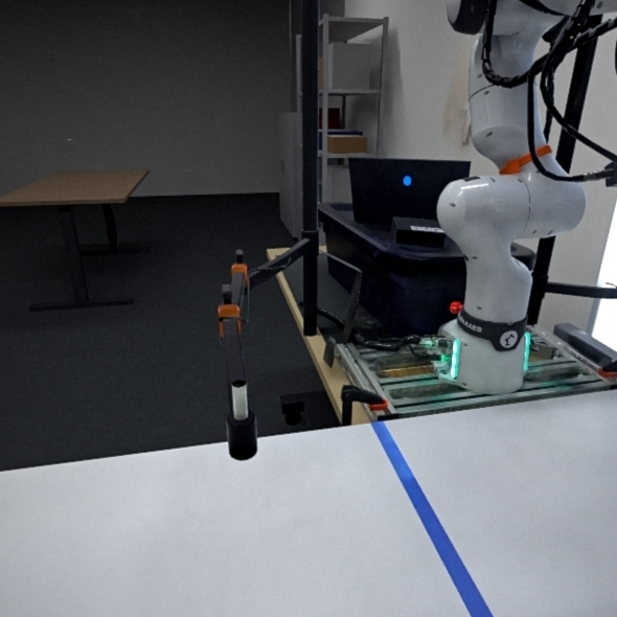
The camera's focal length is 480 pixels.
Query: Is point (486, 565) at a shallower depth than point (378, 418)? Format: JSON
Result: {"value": true}
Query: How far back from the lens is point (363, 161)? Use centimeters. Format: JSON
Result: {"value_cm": 123.8}
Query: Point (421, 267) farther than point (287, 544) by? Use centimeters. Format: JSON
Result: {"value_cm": 43.3}
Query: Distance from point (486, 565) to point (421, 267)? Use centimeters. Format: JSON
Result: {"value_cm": 60.8}
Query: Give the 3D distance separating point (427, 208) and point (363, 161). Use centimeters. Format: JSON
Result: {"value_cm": 22.0}
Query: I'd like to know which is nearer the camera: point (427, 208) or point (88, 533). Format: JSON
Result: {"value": "point (88, 533)"}
